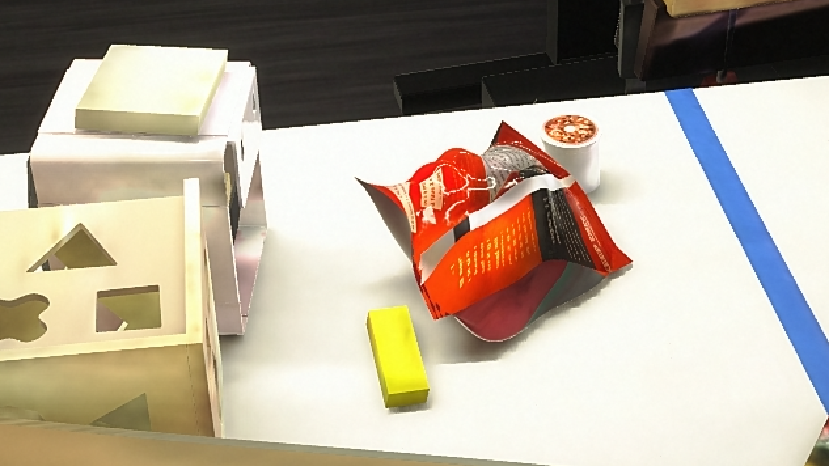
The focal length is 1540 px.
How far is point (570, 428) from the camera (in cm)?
89.9
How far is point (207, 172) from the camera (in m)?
0.903
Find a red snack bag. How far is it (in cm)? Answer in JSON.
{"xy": [486, 261], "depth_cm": 96.3}
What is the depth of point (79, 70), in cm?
98.0
